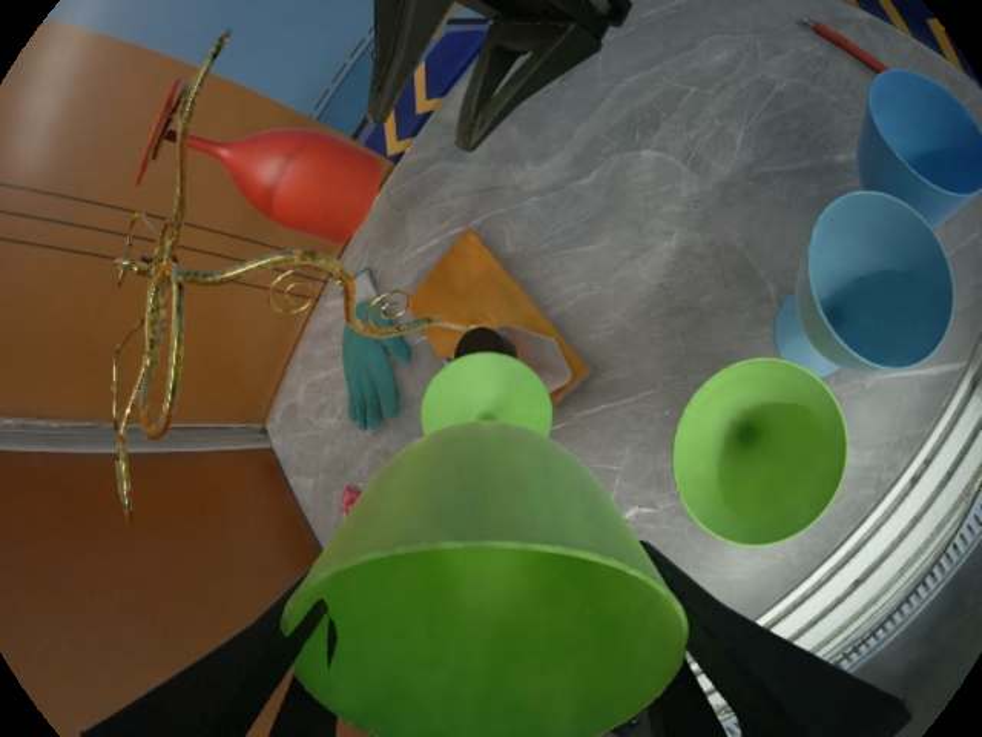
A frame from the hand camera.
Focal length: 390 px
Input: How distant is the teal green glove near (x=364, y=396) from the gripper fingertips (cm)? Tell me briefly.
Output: 44.5 cm from the fingertips.
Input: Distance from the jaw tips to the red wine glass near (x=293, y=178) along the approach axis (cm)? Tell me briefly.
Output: Roughly 18.8 cm ahead of the tips.
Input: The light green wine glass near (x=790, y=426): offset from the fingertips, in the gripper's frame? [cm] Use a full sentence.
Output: Go 18.5 cm to the right, 2.2 cm down and 8.4 cm forward.
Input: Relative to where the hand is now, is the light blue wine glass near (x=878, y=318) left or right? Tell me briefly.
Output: I'd say right.
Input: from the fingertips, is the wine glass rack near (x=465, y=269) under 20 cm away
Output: Nope
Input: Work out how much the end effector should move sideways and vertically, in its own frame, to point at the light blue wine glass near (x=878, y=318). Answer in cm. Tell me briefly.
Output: It's 24.2 cm to the right and 5.0 cm up.
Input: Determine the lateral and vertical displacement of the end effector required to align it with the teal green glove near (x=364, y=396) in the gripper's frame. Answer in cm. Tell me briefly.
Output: Go 15.2 cm to the left and 15.7 cm down.
